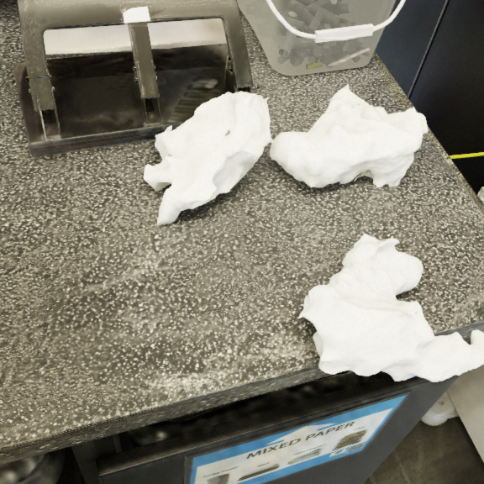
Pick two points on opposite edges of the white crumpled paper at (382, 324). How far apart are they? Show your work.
True size ≈ 13.2 cm
Endpoints: (330, 280), (446, 379)
Apparent size = √((446 − 330)² + (379 − 280)²) = 153 px
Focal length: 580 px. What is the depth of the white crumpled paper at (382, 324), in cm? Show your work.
Distance from the camera = focal length × true size / apparent size = 580 × 13.2 / 153 = 50.0 cm
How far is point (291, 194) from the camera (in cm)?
64.2
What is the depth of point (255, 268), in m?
0.573
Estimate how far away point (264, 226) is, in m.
0.608
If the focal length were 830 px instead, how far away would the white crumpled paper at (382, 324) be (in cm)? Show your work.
Distance from the camera = focal length × true size / apparent size = 830 × 13.2 / 153 = 71.6 cm
